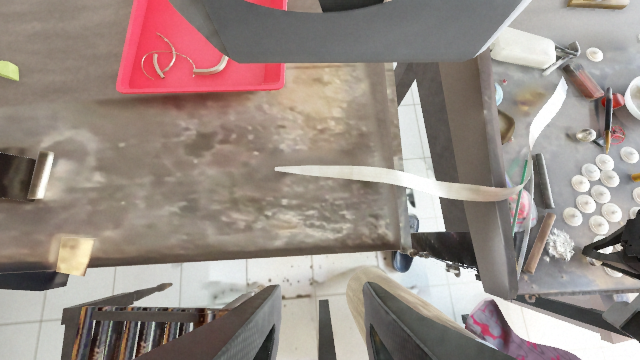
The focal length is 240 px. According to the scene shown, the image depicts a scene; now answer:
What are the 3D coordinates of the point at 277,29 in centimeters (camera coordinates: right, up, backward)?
(-0.3, 1.0, -1.6)

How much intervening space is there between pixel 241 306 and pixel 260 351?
0.02 m

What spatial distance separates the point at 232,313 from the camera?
62 mm

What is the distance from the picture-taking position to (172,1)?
18mm

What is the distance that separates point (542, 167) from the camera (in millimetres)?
379

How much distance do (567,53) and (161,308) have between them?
43.51 inches

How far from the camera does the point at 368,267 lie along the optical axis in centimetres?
110.2

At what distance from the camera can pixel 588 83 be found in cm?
41.1

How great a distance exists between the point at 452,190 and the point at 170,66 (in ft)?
1.59

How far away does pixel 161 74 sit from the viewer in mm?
398

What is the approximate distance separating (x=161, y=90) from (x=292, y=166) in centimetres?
22.3

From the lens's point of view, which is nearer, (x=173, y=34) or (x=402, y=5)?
(x=402, y=5)

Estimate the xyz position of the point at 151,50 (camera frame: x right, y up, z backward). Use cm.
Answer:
(-29.1, 22.4, -41.5)

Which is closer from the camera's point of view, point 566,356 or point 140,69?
point 140,69

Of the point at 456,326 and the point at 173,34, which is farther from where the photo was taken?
the point at 456,326

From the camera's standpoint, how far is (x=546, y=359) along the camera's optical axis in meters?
0.63

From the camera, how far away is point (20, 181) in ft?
1.14
